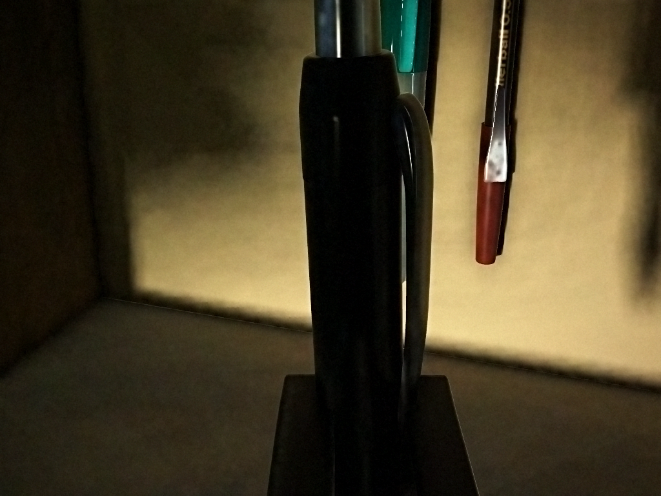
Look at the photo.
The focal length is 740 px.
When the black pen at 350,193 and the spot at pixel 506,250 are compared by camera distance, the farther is the spot at pixel 506,250.
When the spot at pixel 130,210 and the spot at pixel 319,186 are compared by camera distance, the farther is the spot at pixel 130,210.
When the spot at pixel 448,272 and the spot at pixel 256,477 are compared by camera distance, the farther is the spot at pixel 448,272.
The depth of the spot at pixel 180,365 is 30.9 centimetres.
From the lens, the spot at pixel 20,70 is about 28.5 centimetres away.
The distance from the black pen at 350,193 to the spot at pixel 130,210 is 27.6 centimetres.
